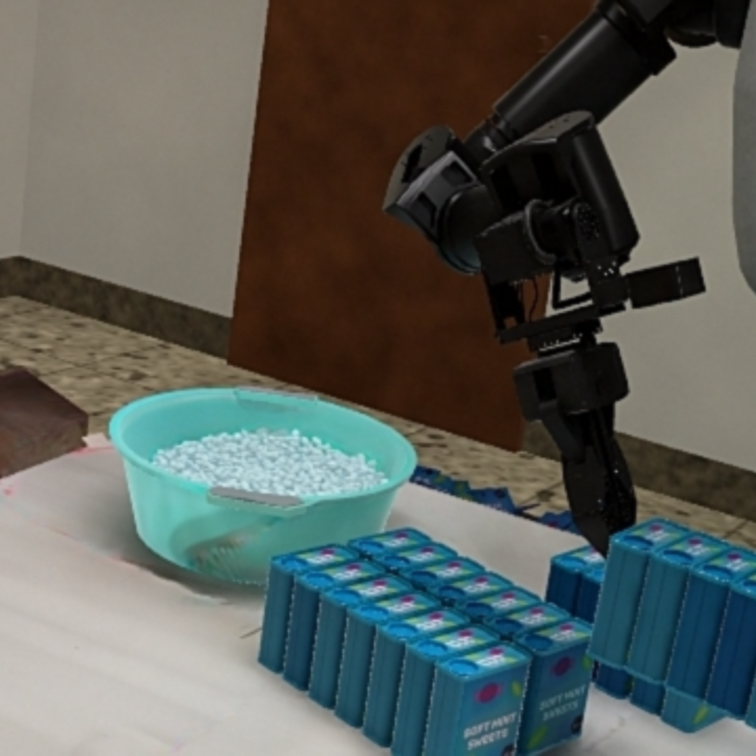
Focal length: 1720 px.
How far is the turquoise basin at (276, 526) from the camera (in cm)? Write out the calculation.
True span ≈ 27.5 cm
Opposite edges: (128, 485), (405, 485)
Span in the image = 405 - 128 = 277 px
Depth = focal length × true span / span in the image = 1720 × 27.5 / 277 = 170.8 cm
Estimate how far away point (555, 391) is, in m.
1.337
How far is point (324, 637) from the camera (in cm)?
146.6
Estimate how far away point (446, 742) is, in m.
1.365
